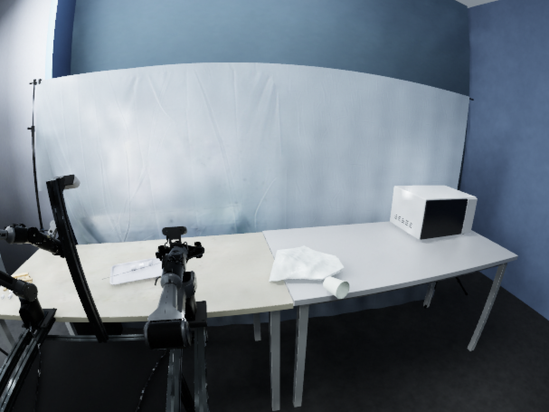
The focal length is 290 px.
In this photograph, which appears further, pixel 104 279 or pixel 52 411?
pixel 104 279

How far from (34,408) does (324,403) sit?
1330 mm

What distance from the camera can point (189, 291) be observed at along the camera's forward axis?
0.801 m

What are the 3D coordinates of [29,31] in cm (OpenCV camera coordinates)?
(-172.9, -126.1, 131.4)

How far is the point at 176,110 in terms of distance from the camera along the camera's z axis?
1.480 metres

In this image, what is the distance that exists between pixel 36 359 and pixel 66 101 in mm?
1364

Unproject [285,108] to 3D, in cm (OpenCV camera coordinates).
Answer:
(5.7, -53.7, 156.1)

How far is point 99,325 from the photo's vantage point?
0.748 metres

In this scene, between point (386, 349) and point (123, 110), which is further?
point (386, 349)

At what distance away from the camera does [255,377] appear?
148.7 cm

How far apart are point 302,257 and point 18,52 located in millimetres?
2356

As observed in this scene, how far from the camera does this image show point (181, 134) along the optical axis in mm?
1529

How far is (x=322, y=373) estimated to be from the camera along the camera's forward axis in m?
1.504

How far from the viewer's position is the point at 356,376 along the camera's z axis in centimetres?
146.2

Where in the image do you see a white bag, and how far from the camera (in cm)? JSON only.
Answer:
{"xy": [319, 267], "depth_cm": 116.2}

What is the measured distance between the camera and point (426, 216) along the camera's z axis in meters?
1.447

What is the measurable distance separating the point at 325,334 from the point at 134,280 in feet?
4.310

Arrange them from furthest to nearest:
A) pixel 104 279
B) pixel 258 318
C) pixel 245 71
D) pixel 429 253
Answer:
pixel 258 318
pixel 245 71
pixel 429 253
pixel 104 279

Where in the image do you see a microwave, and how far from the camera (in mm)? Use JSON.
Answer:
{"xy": [440, 220], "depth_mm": 1479}
